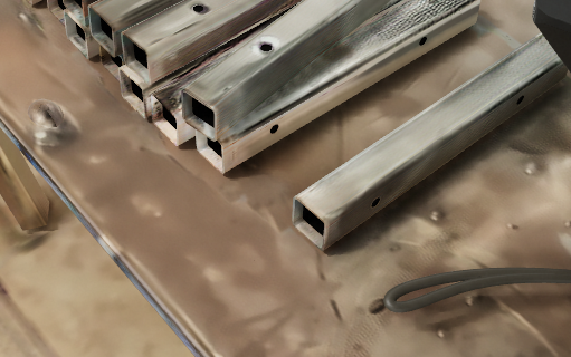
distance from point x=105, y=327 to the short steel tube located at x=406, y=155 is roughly ninety-eight centimetres
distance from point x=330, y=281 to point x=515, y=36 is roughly fourteen centimetres
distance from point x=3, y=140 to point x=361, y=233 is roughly ninety-nine centimetres
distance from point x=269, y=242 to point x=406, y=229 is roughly five centimetres
